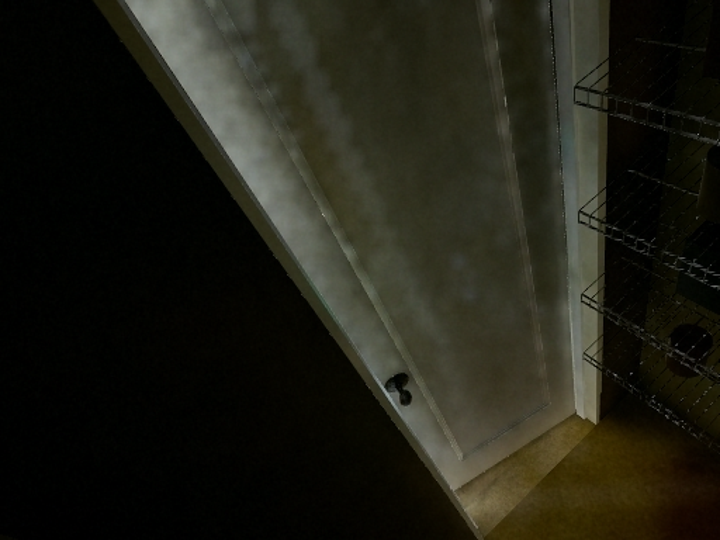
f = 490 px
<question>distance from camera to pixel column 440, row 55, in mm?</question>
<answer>around 792 millimeters</answer>
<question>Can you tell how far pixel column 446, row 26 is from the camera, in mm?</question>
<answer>around 766 millimeters</answer>
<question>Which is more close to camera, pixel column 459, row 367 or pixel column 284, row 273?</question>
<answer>pixel column 284, row 273</answer>
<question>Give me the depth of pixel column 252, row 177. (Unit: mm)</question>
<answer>around 773 millimeters</answer>
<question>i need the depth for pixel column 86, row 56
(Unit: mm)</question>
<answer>around 426 millimeters</answer>
